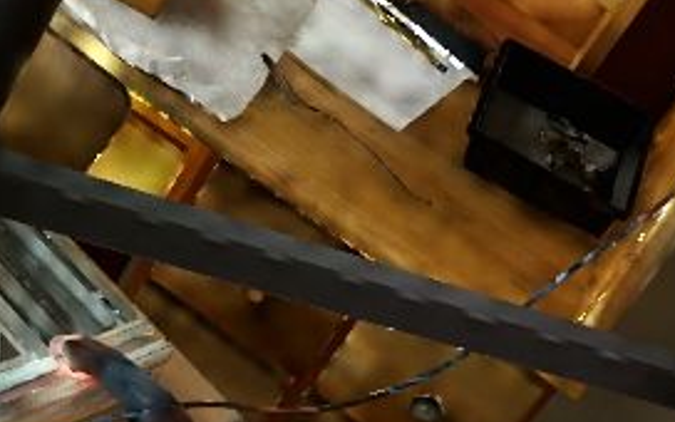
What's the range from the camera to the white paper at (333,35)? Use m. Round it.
It's roughly 1.8 m from the lens.

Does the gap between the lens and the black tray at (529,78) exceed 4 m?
no

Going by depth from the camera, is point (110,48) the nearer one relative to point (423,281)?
no

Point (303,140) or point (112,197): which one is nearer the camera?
Pretty sure it's point (112,197).

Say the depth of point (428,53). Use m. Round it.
Maybe 1.9 m.

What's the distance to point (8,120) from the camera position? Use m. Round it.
Estimated at 1.5 m.

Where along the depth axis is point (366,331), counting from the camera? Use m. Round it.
1.6 m, roughly.

